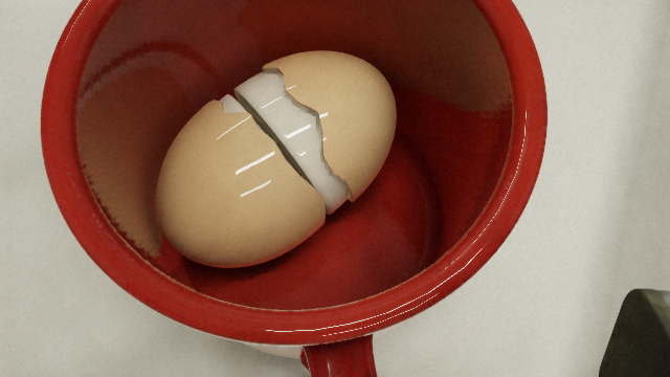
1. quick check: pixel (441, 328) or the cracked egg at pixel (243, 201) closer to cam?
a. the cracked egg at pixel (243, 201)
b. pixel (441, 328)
a.
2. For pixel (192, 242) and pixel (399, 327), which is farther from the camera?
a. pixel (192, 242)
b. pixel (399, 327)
b.
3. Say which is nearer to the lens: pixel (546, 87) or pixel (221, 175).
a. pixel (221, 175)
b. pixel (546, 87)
a.
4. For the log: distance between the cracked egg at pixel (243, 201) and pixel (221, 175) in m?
0.008 m
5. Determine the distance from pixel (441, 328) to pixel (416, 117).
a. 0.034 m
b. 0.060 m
b.
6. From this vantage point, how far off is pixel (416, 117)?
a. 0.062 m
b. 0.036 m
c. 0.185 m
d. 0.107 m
c.
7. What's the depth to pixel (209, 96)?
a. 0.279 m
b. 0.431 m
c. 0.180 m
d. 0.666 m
c.
